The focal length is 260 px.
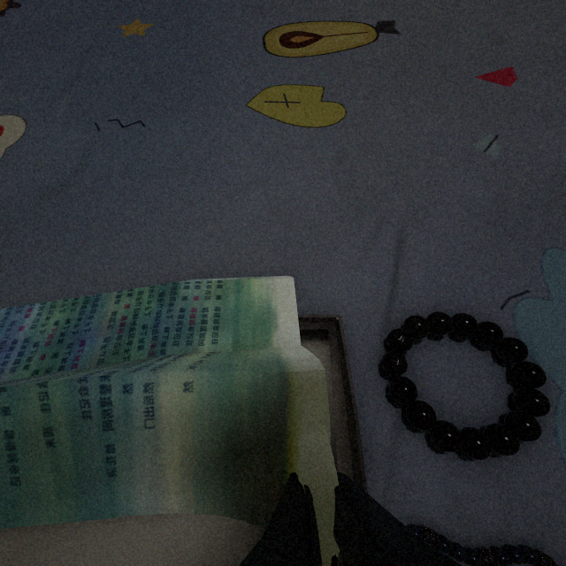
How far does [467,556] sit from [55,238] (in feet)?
1.136

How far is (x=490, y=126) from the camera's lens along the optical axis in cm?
25.1

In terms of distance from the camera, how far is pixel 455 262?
194mm

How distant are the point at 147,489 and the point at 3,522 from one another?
4.8 centimetres

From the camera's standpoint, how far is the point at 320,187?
0.749ft

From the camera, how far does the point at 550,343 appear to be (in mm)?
168

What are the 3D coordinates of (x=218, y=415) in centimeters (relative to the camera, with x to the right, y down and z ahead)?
(-2.0, 4.2, 8.2)

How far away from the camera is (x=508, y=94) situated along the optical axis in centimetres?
27.1

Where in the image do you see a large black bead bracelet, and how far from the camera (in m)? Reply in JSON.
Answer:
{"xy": [435, 321], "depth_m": 0.162}

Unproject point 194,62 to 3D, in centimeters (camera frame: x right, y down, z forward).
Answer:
(-11.2, -27.7, 32.3)

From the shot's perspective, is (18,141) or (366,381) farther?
(18,141)

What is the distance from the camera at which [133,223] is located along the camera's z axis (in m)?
0.223

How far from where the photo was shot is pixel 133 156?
0.255 m

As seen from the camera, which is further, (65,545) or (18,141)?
(18,141)

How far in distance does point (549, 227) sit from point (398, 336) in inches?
6.48

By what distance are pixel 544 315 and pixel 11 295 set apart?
0.389m

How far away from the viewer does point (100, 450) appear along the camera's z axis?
0.083 meters

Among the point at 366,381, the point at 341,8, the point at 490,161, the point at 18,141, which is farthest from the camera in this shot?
the point at 341,8
